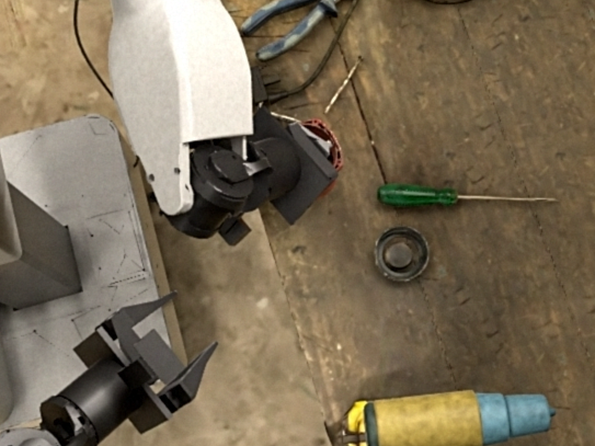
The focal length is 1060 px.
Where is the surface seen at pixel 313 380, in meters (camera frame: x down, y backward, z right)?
(0.175, -1.185, 0.019)

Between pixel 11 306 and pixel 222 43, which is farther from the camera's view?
pixel 11 306

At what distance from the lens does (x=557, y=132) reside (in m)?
1.233

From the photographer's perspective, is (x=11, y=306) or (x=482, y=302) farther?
(x=11, y=306)

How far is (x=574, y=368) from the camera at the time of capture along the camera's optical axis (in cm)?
118.0

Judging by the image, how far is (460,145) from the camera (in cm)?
123.3

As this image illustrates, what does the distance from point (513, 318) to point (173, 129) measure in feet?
1.644

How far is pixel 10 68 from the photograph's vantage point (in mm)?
2187

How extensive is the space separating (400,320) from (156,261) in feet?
2.737

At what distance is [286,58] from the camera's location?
1.258 meters

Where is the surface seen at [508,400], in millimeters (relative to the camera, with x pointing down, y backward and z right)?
(165, -988, 197)

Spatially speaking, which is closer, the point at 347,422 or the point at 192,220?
the point at 192,220

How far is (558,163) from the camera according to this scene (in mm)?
1226

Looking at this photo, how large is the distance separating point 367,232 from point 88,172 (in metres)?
0.822

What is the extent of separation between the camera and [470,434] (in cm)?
97.1

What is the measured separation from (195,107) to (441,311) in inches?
17.62

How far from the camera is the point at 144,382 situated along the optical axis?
90.9 cm
